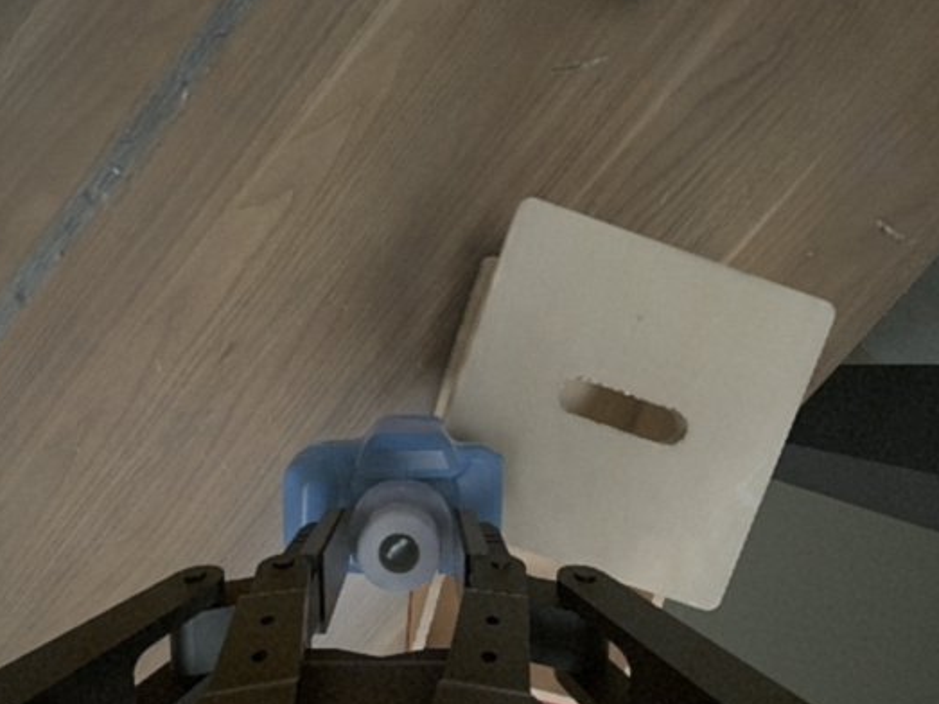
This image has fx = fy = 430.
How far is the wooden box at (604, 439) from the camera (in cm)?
19.0
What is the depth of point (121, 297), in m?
0.297
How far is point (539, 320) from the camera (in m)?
0.189
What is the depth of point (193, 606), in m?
0.090
